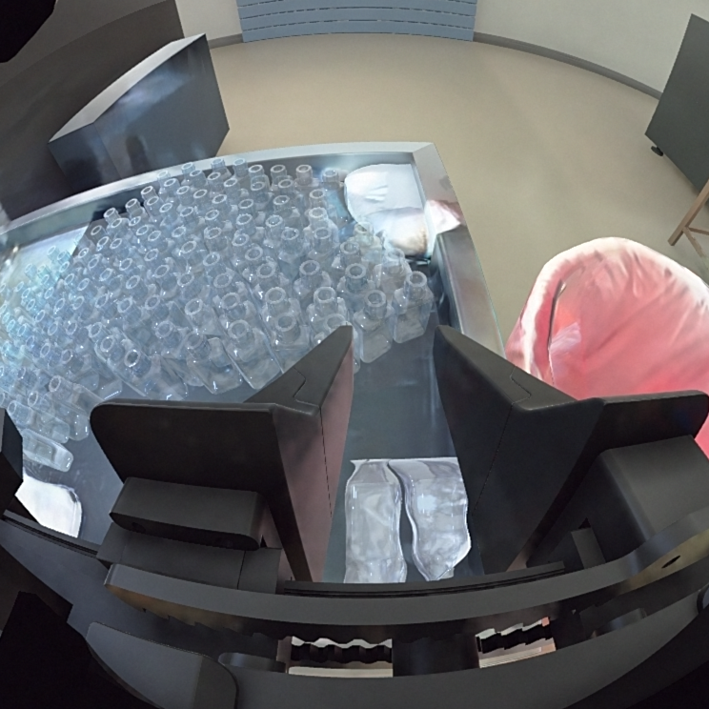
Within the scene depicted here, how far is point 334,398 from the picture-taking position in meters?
0.075

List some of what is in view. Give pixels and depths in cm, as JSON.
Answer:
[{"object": "clear bottle", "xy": [157, 384], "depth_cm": 28.7}, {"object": "silvery plastic packet", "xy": [368, 491], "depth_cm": 26.3}]

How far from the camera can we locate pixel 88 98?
759mm

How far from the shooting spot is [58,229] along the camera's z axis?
19.16 inches

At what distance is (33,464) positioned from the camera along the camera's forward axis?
0.951ft

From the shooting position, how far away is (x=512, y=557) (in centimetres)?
5.9

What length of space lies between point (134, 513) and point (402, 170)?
504mm

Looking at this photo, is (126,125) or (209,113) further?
(209,113)

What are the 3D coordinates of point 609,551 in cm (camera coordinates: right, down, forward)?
(3.5, 2.7, 3.5)

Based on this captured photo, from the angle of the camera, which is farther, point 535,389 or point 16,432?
point 535,389

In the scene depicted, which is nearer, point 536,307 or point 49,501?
point 49,501

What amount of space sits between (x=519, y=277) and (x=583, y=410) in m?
1.447

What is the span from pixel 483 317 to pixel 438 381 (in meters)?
0.225

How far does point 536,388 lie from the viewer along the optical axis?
0.218 feet

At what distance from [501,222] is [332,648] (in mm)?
1700

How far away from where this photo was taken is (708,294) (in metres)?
0.437

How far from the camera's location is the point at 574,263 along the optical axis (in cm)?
44.9

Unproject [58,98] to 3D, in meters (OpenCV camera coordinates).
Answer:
(-0.901, -0.788, 0.626)
